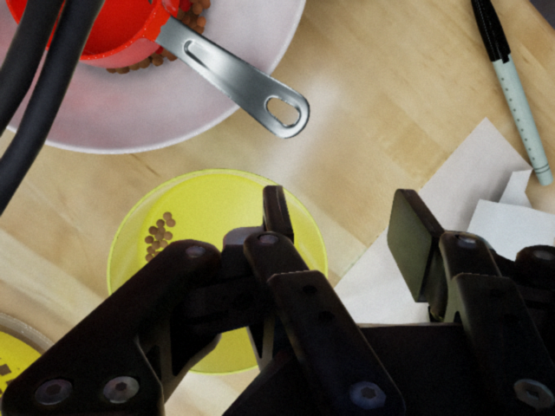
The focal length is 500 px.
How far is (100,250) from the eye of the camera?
305 millimetres

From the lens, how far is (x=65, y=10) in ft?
0.269

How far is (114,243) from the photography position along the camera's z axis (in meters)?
0.257

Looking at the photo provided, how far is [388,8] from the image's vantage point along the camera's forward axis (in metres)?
0.293

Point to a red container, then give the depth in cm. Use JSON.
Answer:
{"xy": [127, 32], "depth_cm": 24.8}

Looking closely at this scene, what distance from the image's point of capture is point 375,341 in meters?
0.096

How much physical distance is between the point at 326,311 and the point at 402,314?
0.855 ft

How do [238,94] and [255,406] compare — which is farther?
[238,94]

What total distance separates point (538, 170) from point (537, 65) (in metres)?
0.066

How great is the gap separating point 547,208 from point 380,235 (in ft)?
0.386

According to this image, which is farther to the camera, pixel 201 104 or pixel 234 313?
pixel 201 104

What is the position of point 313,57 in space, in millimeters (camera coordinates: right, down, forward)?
(21, -89, 294)

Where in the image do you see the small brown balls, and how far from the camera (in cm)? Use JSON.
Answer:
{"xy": [158, 236], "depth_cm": 30.2}

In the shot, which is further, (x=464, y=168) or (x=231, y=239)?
(x=464, y=168)

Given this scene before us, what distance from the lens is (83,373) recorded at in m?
0.081

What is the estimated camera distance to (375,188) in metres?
0.318

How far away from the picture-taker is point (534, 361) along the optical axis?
0.272 feet

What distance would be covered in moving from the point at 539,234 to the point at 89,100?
0.912ft

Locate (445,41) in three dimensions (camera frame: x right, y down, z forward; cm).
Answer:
(10.1, -10.1, 30.2)

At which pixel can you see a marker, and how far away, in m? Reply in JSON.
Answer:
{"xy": [530, 135], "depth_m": 0.314}
